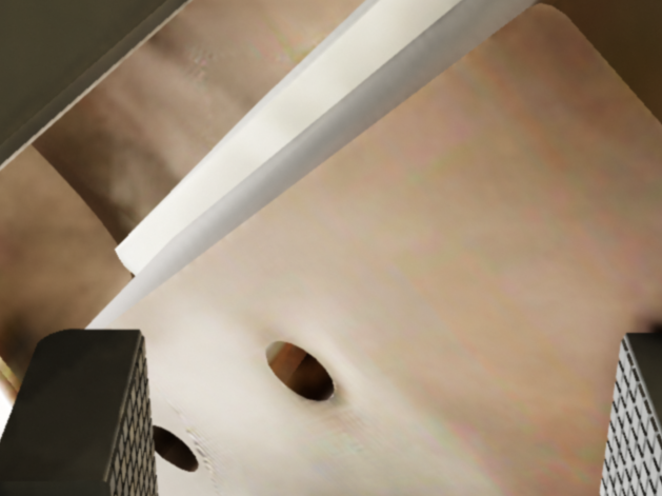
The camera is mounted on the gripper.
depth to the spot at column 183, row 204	18.0 centimeters
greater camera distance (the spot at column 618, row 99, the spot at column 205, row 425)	the spot at column 205, row 425
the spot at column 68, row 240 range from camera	26.8 centimeters
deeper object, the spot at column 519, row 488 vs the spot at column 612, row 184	the spot at column 519, row 488
